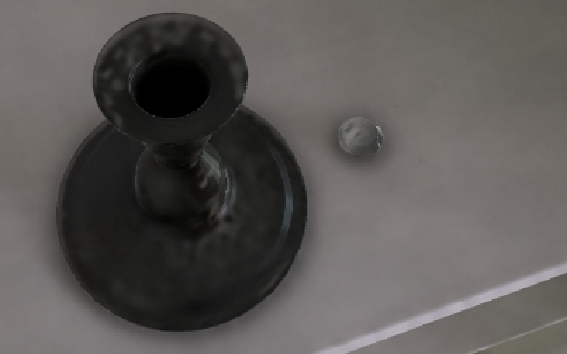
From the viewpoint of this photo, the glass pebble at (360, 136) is 0.271 m away.
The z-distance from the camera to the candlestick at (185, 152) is 0.196 m.
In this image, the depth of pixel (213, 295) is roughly 0.239 m.
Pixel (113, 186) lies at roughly 0.249 m from the camera.
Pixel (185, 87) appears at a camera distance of 0.204 m.
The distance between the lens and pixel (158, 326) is 0.236 m.
